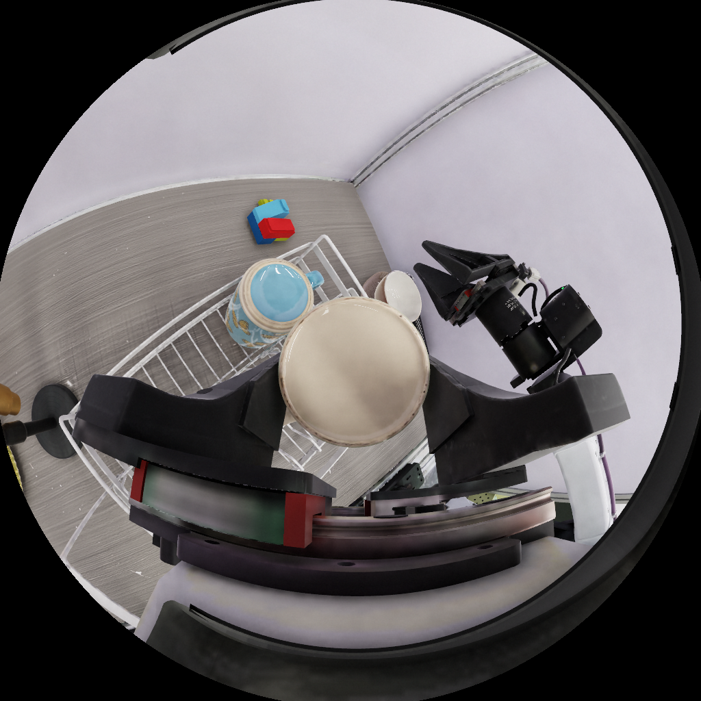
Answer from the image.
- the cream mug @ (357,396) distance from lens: 4.5 inches
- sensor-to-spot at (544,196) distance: 11.7 inches
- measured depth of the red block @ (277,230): 14.7 inches
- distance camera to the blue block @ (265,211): 14.4 inches
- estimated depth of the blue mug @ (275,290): 9.6 inches
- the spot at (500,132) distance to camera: 11.4 inches
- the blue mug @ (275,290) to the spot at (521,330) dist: 11.0 inches
